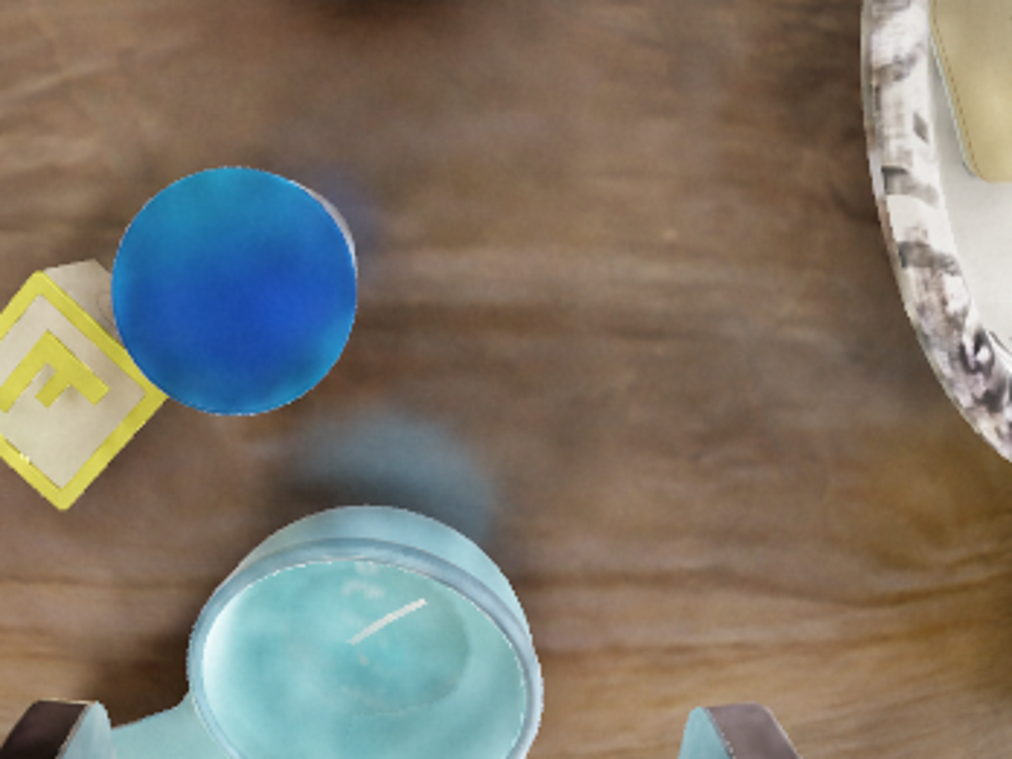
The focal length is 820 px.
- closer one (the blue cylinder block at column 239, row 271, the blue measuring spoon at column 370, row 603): The blue cylinder block
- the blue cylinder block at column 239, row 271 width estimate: 2.9 centimetres
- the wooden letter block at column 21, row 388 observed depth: 12.2 centimetres
